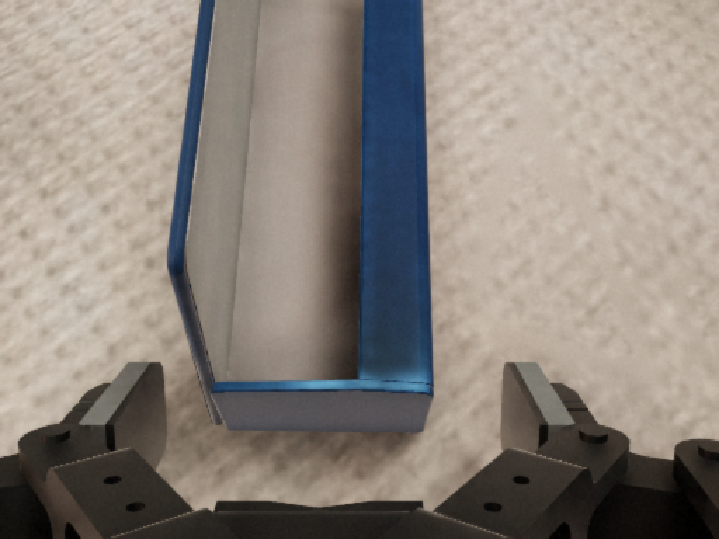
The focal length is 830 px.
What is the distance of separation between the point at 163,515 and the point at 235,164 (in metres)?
0.11

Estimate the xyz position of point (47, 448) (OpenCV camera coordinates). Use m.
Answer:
(-0.052, 0.030, 0.137)

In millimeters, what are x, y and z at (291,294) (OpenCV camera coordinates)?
(-18, 7, 221)

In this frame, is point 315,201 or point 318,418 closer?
point 318,418

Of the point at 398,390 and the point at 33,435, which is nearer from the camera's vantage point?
the point at 33,435

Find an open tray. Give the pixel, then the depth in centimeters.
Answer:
(332, 143), 24.3 centimeters

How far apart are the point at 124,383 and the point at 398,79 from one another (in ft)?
0.34

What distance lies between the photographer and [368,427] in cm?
20.3

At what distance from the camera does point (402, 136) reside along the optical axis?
0.21 m

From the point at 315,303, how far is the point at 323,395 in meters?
0.04

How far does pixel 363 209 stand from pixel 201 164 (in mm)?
61

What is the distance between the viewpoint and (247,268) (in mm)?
225

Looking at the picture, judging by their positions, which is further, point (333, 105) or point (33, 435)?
point (333, 105)

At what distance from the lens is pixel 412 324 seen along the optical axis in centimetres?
18.6

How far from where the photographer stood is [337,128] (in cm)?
24.6

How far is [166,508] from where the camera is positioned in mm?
109

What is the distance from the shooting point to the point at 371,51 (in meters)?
0.22

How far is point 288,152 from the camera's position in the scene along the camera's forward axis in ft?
0.79
